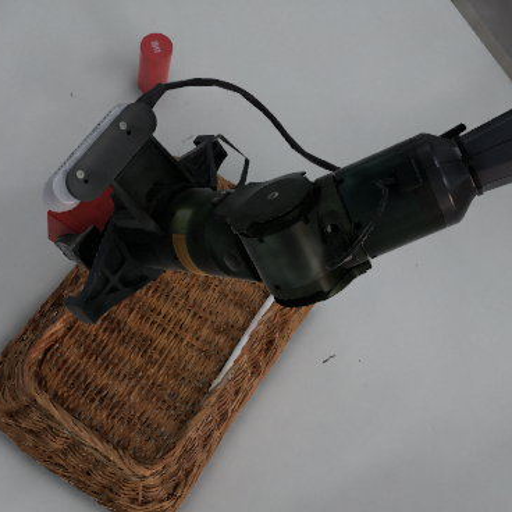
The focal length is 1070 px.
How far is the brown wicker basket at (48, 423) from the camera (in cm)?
88.8
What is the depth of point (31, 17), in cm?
100.6
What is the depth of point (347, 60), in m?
1.03
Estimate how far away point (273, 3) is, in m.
1.04
